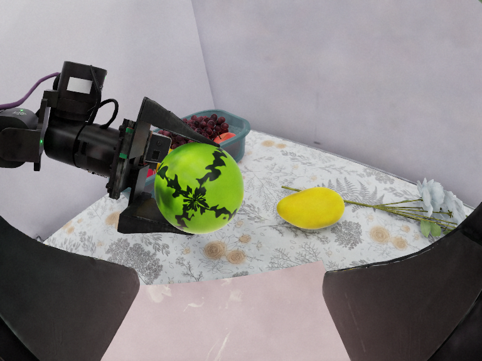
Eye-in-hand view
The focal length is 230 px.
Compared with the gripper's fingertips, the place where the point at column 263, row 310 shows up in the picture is lower.
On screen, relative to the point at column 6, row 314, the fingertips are higher.
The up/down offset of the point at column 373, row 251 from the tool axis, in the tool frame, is 5.4 inches down.
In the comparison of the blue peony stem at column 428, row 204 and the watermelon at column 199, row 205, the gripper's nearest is the watermelon.
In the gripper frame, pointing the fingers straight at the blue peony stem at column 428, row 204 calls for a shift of 12.9 inches to the right and 2.4 inches down.
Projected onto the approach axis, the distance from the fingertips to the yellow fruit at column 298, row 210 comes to 9.0 inches.
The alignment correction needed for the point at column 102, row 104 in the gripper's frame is 5.8 inches to the left and 3.4 inches up.
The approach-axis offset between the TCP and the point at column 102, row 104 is 5.7 inches.
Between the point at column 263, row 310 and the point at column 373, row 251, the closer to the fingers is the point at column 263, row 310.
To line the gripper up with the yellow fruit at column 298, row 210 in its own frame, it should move 3.7 inches to the right and 3.0 inches down.
